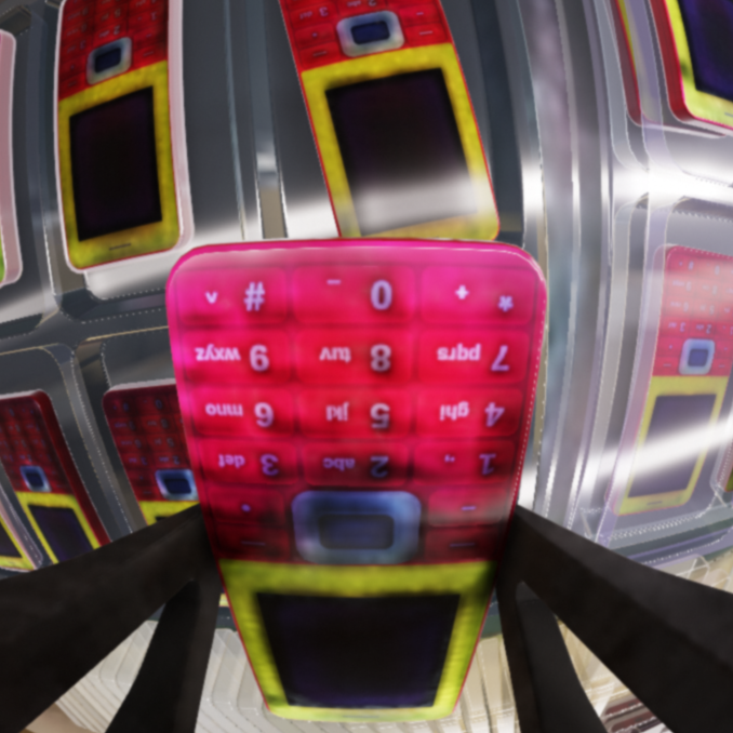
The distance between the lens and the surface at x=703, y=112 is 93 mm.
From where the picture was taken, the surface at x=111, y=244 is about 129 mm away.
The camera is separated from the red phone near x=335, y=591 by 70 mm.
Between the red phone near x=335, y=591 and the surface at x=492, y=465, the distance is 37 mm.
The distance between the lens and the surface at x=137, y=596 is 42 mm.
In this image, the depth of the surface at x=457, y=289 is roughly 52 mm.
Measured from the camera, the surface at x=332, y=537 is 64 mm away.
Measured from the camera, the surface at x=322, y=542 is 65 mm away.
